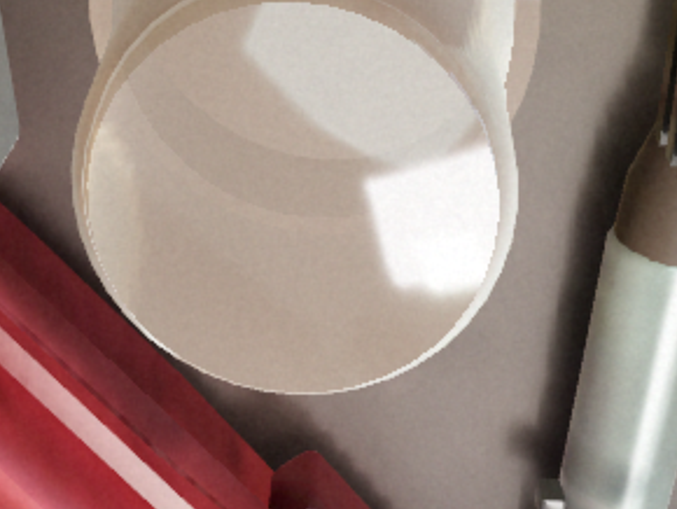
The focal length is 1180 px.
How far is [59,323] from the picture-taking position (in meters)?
0.14

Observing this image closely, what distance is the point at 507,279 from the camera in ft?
0.52

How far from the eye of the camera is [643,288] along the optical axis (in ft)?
0.47

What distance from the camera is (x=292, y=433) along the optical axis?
17.0cm

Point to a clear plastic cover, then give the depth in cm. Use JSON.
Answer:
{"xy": [365, 222], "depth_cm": 7.8}

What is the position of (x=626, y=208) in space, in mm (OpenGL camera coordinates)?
(34, 5, -143)

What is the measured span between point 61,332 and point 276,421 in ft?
0.13

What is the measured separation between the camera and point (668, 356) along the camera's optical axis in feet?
0.48

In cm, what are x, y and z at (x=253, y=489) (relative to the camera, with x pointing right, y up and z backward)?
(-1.2, -3.3, -16.1)

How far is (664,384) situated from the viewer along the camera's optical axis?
14.7cm

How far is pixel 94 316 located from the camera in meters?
0.15

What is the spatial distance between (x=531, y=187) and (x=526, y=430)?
0.126 feet

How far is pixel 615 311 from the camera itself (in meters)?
0.15
